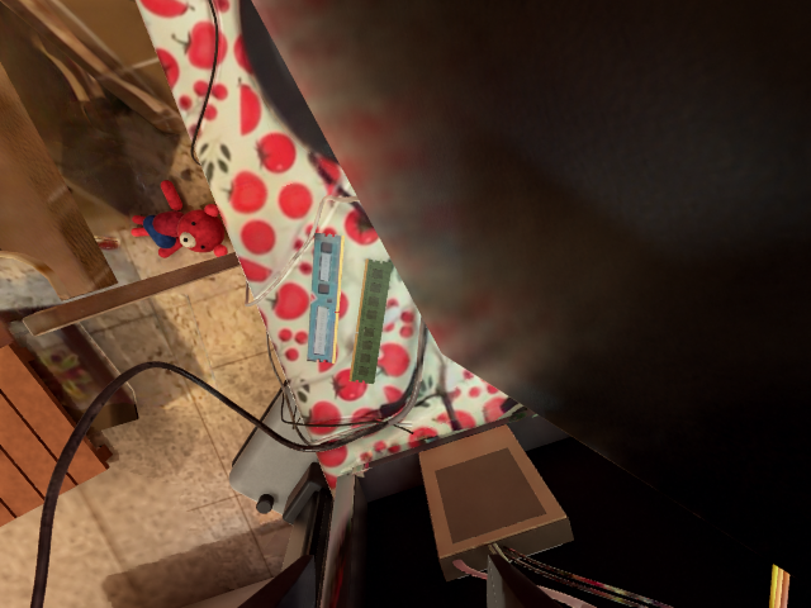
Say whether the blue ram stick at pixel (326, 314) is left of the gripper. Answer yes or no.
yes
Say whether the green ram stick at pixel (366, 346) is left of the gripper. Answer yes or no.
yes
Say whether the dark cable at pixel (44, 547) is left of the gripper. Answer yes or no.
yes
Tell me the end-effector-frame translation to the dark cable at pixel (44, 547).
264 mm left; 132 mm down; 188 mm forward
